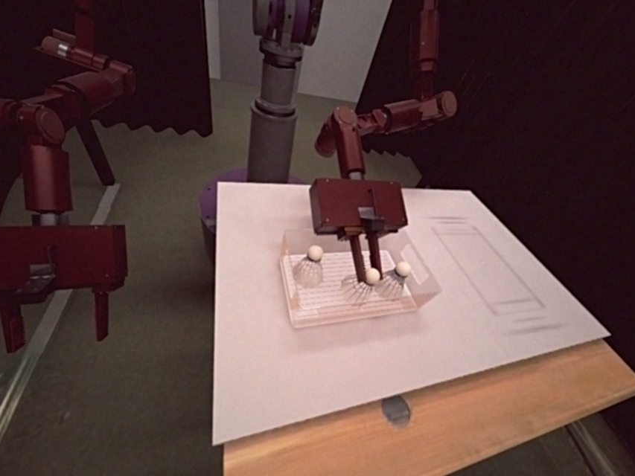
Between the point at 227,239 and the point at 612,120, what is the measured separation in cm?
183.9

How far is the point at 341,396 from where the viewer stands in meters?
0.35

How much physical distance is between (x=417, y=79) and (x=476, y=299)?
1.985 feet

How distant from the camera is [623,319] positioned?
1123 millimetres

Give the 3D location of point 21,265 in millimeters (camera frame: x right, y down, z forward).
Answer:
(-389, 37, 312)

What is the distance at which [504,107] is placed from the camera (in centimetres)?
164.9

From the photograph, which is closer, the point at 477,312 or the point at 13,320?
the point at 13,320

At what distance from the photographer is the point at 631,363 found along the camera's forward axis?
1105mm

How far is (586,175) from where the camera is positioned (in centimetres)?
132.3

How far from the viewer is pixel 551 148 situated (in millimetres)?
1455

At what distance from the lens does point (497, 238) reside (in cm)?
70.4

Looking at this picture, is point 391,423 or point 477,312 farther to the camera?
point 477,312

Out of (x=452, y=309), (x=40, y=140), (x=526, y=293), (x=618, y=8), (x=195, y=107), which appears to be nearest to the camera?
(x=40, y=140)

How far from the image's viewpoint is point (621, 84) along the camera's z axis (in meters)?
1.21

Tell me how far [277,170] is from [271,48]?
0.36 metres

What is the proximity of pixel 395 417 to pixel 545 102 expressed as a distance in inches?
75.33

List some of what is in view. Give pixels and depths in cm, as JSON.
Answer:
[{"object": "white shuttlecock", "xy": [373, 275], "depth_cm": 39.2}]

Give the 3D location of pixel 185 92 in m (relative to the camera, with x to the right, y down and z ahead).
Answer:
(-0.935, -1.025, 1.718)
